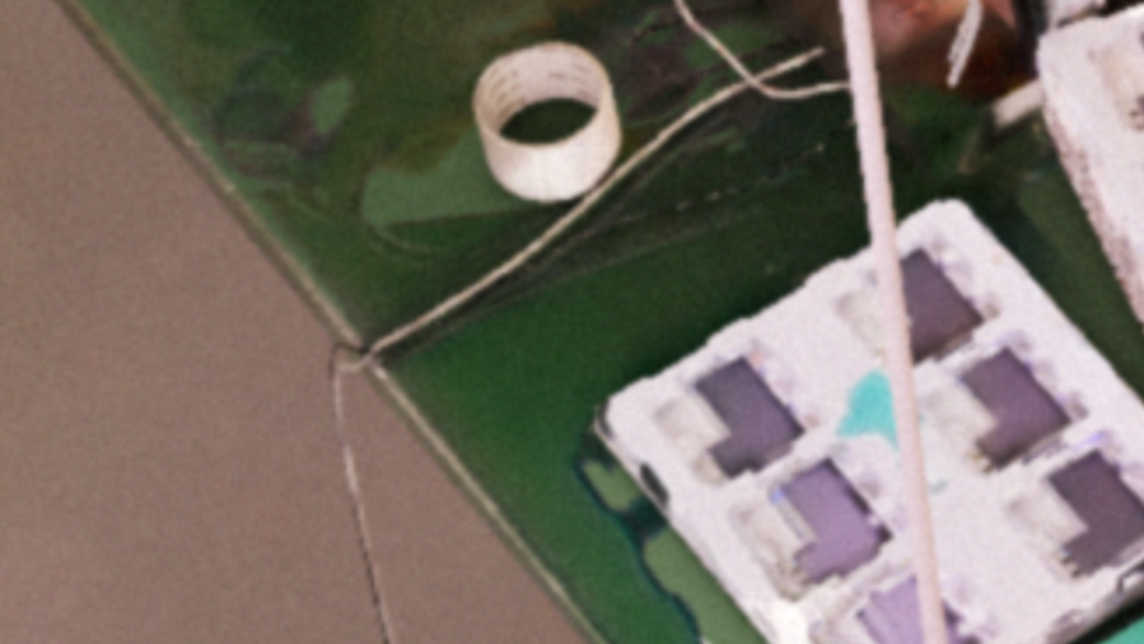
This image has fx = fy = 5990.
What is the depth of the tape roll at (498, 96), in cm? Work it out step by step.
Physical span ≈ 10.5 cm
Edges: (529, 45), (567, 199)
Span in the image = √((567 − 529)² + (199 − 45)²) = 159 px
Depth = focal length × physical span ÷ span in the image = 5990 × 10.5 ÷ 159 = 395.6 cm
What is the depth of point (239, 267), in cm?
487.4
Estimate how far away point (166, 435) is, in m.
4.783
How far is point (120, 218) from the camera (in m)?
4.908
